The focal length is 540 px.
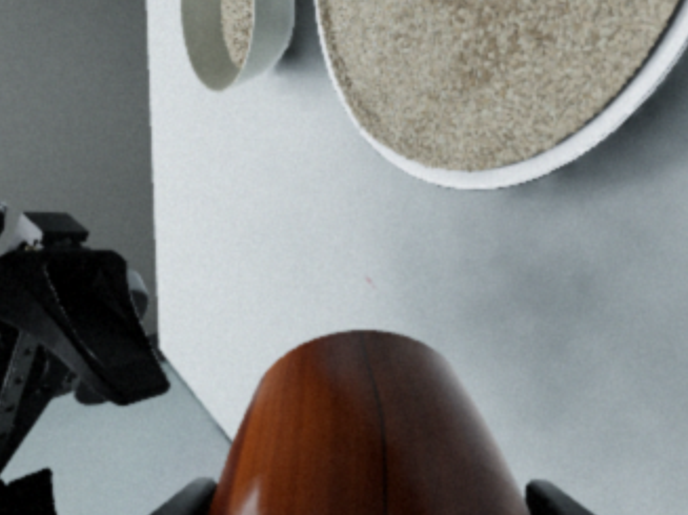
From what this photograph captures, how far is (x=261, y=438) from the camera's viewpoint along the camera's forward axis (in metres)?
0.123

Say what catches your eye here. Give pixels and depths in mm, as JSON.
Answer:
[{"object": "rice", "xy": [503, 9], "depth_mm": 217}]

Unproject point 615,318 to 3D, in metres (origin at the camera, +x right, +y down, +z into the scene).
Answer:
(0.126, 0.027, 0.253)

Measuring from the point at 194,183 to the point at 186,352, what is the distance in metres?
0.242

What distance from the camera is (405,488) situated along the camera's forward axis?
10.4 cm

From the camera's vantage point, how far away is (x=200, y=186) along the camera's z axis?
606mm

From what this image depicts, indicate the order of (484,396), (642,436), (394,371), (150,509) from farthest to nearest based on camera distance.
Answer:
(150,509) → (484,396) → (642,436) → (394,371)

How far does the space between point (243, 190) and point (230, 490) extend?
1.414 feet

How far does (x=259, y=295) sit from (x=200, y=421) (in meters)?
0.267

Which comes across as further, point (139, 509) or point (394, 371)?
point (139, 509)

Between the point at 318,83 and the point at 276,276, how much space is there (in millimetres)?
187

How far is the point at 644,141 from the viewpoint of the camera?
22.4cm

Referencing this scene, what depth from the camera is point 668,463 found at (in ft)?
0.815

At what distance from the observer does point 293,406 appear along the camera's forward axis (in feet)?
0.412

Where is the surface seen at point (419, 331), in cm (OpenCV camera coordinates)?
(5.0, 4.6, 36.2)

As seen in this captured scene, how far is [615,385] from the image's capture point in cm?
26.0

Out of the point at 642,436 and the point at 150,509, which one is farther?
the point at 150,509

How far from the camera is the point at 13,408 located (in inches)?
10.14
